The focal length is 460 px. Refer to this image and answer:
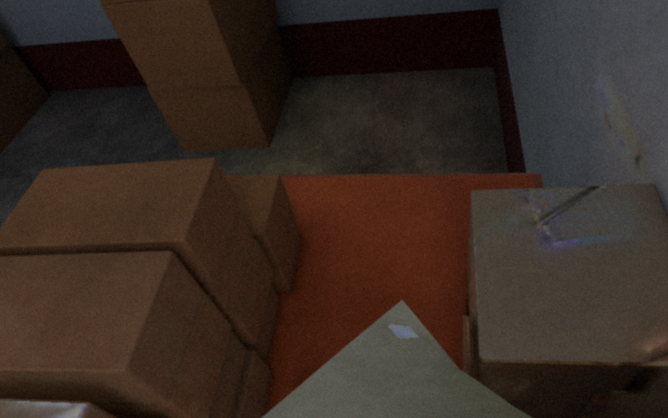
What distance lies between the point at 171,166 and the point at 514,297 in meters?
0.37

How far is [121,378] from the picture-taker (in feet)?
1.16

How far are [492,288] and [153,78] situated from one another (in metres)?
1.76

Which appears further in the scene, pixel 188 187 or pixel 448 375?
pixel 188 187

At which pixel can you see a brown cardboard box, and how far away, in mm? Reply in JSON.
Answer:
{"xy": [586, 302], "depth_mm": 425}

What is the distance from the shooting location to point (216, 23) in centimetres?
162.5

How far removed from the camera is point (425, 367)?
380 mm

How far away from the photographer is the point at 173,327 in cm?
40.4

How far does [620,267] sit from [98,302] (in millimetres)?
477

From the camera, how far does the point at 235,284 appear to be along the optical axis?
1.718 feet

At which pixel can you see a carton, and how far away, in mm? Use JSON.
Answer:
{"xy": [207, 326], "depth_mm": 459}

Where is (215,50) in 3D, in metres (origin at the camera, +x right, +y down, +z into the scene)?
(-0.426, -0.570, 1.705)

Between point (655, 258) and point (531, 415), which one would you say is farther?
point (531, 415)

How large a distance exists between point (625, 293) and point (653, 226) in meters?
0.09

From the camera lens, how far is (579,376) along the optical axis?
411mm

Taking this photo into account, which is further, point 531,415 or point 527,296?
point 531,415

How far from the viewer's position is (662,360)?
1.242ft

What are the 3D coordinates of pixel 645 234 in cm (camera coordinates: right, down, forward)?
(32.0, 2.7, 45.9)

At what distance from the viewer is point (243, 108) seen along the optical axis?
6.310 feet
